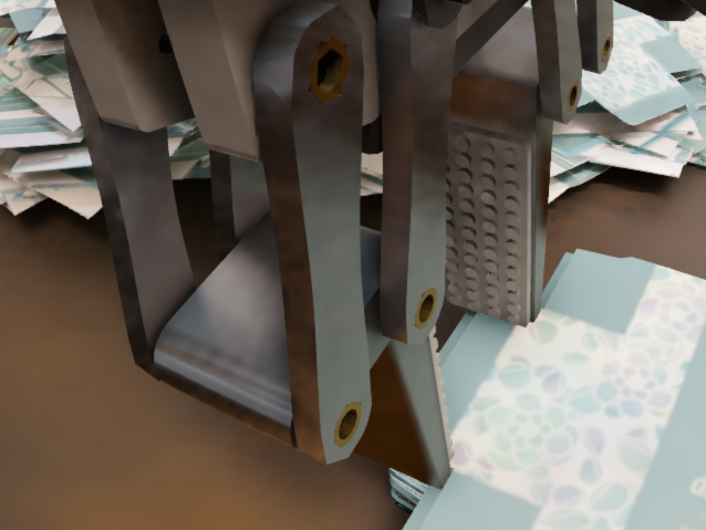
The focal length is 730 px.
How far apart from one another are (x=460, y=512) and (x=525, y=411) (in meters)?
0.028

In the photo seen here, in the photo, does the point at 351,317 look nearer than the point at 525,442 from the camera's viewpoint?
Yes

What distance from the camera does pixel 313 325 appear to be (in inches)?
2.95

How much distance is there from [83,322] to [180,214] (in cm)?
5.7

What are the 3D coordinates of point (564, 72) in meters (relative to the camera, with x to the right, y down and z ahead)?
(0.036, -0.034, 0.120)

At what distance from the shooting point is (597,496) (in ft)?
0.445

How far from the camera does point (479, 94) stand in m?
0.132

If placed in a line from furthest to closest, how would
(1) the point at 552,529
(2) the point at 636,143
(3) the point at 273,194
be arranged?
(2) the point at 636,143, (1) the point at 552,529, (3) the point at 273,194

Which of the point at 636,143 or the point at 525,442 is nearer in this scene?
the point at 525,442

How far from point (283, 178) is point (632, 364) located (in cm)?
11.7

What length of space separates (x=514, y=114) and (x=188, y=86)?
0.080 m

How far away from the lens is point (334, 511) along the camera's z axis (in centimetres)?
17.9

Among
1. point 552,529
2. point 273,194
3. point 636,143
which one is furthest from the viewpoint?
point 636,143

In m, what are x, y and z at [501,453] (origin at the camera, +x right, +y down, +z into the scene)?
(0.031, 0.039, 0.147)

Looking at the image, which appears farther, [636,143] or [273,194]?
[636,143]

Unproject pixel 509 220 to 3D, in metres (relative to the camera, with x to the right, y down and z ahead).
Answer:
(0.032, -0.009, 0.146)

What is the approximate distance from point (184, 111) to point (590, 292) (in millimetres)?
123

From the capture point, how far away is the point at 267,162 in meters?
0.066

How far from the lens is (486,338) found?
0.554ft

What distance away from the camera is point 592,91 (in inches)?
9.36

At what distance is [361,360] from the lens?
0.086m

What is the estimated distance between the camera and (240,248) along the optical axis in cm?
10.5

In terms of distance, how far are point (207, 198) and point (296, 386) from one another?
205 mm
